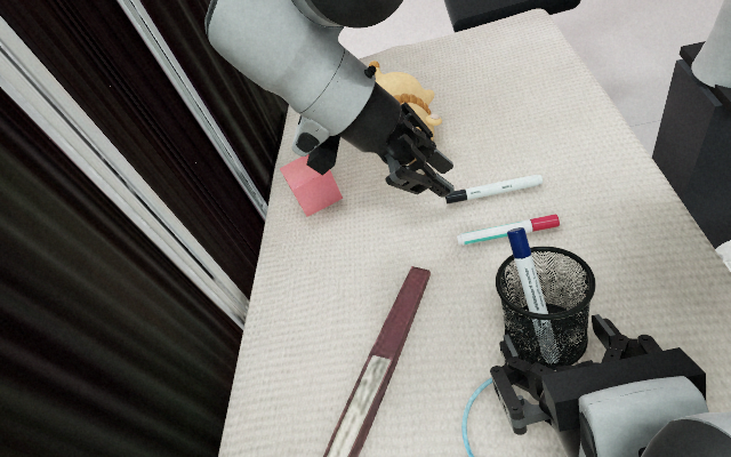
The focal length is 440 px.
distance from the white marker at pixel (467, 237) to the black mesh pen cup at pixel (568, 330) is roughly 0.215 m
Seen from the camera, the black mesh pen cup at pixel (568, 330) lies at a depth of 0.409 m.
The dark red strip at pixel (345, 431) appears at a camera distance of 0.476 m.
